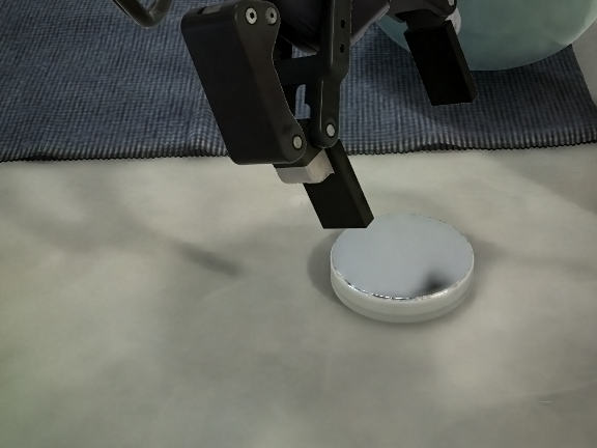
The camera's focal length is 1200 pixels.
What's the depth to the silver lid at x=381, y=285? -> roughly 0.510 metres
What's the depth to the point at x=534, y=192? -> roughly 0.584 metres
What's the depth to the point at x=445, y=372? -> roughly 0.485 metres
